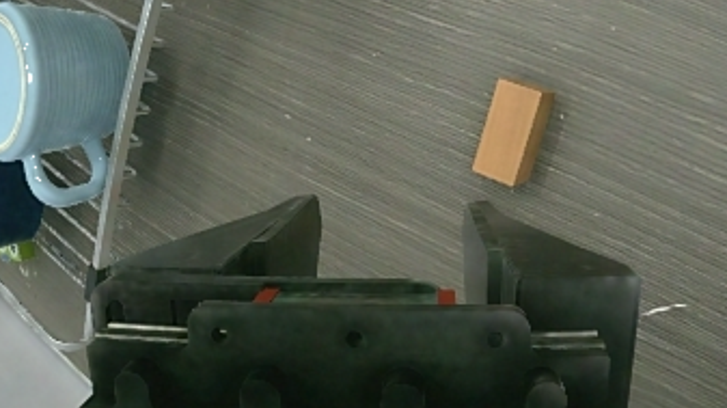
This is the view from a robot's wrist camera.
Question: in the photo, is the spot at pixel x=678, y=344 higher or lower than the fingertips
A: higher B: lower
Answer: B

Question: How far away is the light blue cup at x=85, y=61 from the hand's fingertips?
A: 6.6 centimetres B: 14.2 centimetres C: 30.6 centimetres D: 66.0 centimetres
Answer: C

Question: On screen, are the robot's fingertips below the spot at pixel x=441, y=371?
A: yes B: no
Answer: B

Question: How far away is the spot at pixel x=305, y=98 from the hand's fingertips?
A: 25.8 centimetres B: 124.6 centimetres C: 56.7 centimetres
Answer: A

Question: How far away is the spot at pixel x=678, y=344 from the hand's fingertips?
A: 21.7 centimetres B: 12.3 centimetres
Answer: A

